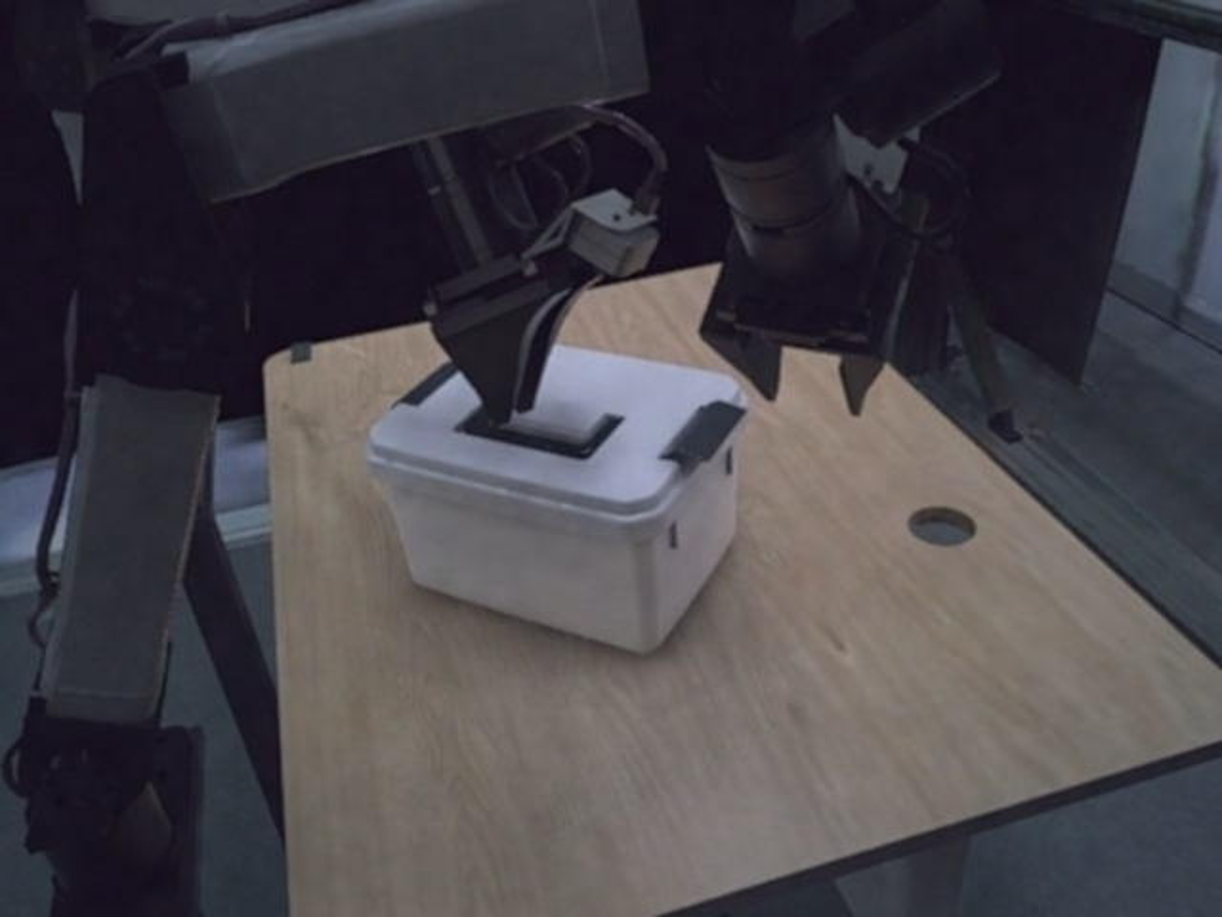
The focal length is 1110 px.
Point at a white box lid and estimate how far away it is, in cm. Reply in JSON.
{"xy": [602, 413], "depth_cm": 78.8}
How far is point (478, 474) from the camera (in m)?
0.747
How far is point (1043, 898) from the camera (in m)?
1.274
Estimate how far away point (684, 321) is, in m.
1.206
